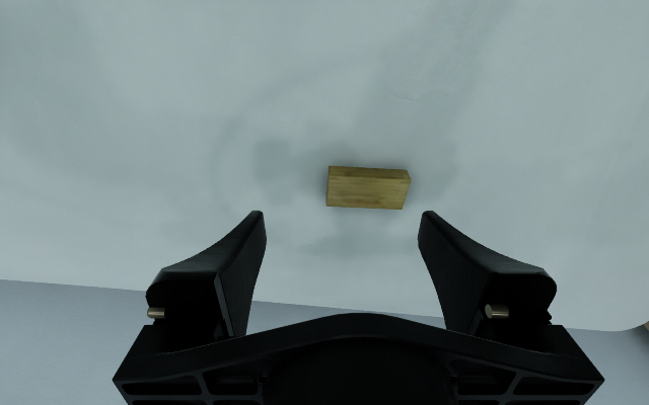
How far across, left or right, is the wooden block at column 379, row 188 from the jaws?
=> right 3 cm
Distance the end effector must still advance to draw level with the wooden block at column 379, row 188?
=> 6 cm
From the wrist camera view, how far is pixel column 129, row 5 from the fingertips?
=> 17 cm
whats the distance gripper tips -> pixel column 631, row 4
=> 20 cm
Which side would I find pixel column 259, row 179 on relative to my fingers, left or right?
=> left
